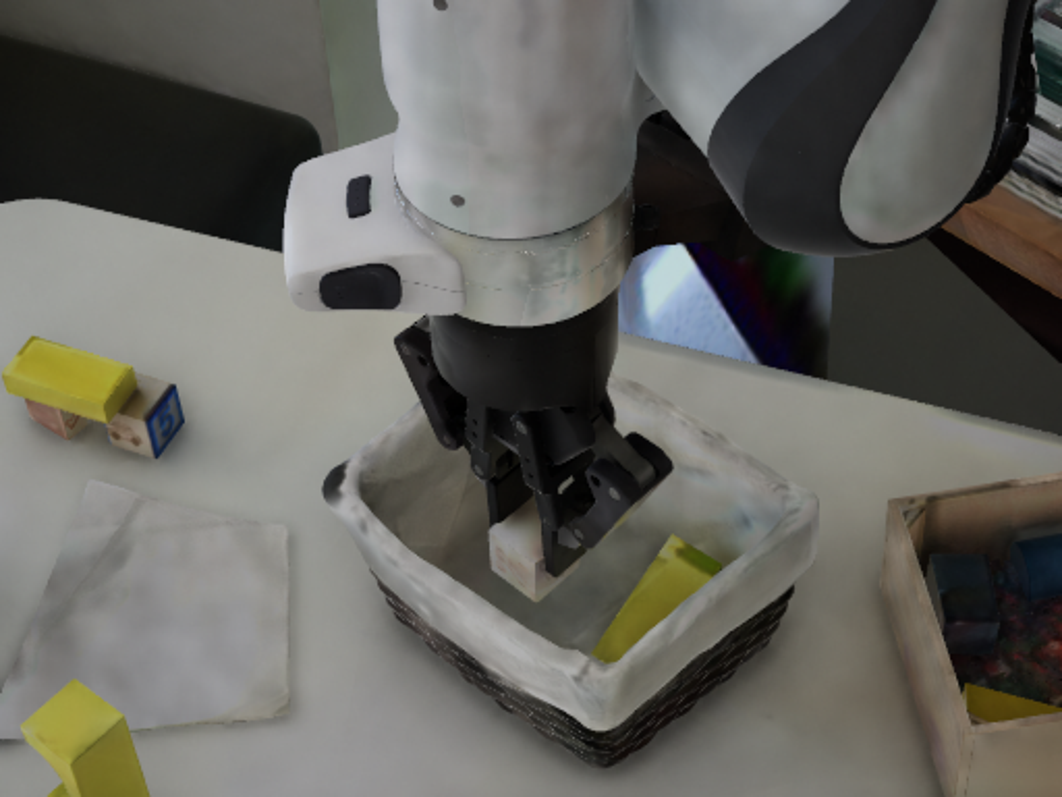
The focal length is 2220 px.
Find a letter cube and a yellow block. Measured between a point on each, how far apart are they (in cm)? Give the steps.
Letter cube: pixel (156, 411), depth ≈ 111.0 cm
Yellow block: pixel (42, 364), depth ≈ 111.5 cm
Gap in the image plane ≈ 6.3 cm
Depth gap = 111.5 - 111.0 = 0.5 cm
Total distance = √(gap in the image plane² + depth gap²) = √(6.3² + 0.5²) = 6.3 cm
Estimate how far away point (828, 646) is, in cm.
102.5
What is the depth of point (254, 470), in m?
1.118
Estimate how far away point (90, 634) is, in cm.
104.8
